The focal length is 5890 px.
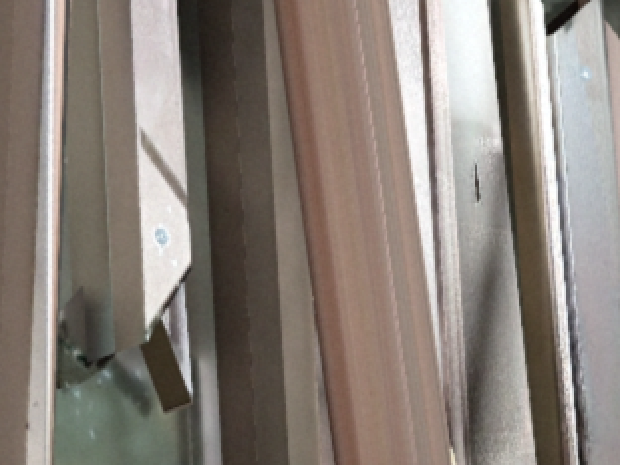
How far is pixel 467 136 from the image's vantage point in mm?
2865

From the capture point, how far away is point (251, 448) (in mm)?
2770

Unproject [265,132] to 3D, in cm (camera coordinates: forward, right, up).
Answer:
(279.2, -2.1, 4.8)

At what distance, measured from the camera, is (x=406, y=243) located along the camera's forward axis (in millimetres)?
2768

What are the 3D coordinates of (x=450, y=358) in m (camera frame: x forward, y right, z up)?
(2.801, 0.067, -0.060)

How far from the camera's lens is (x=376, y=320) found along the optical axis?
274.8 cm

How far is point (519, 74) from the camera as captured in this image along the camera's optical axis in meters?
2.961

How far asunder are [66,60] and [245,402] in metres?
0.189

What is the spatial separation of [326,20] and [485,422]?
21.0cm

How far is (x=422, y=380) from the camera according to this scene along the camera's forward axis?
275.6cm

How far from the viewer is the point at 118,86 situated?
8.997 ft

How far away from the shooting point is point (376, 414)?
2.738 meters

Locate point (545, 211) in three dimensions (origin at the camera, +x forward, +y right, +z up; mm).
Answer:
(2935, 117, 10)

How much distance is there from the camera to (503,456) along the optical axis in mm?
2816
